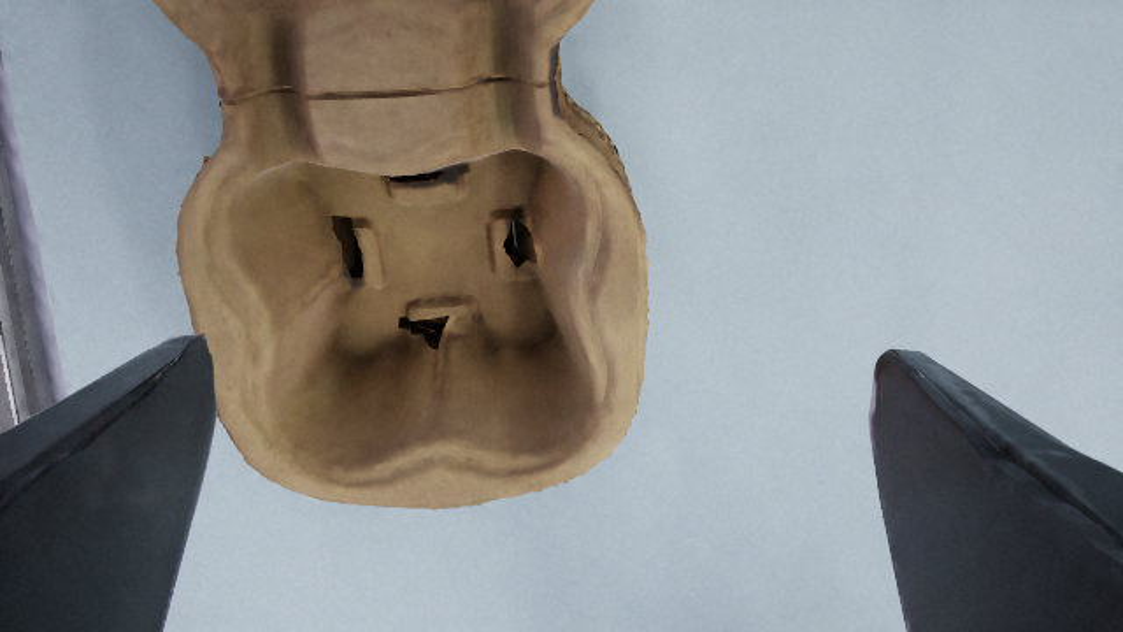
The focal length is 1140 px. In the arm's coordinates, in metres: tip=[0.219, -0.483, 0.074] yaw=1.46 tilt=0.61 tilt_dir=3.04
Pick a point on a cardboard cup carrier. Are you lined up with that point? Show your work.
Cardboard cup carrier: at (255, 220)
Going straight down, the gripper lands at: (547, 150)
Error right in the image: about -0.069 m
Error up in the image: about -0.020 m
Image right, in the arm's axes = (cos(yaw), sin(yaw)) = (cos(1.46), sin(1.46)) = (0.111, 0.994)
Image up, in the arm's axes = (-sin(yaw), cos(yaw)) = (-0.994, 0.111)
Move = error right * image right + error up * image up = -0.069 * (0.111, 0.994) + (-0.020) * (-0.994, 0.111) = (0.012, -0.071) m
Target = tip + move = (0.219, -0.483) + (0.012, -0.071) = (0.231, -0.554) m
Length of the move = sqrt(0.012^2 + (-0.071)^2) = 0.072 m
Lined up (within 0.02 m)? 0.072 >= 0.02, so no
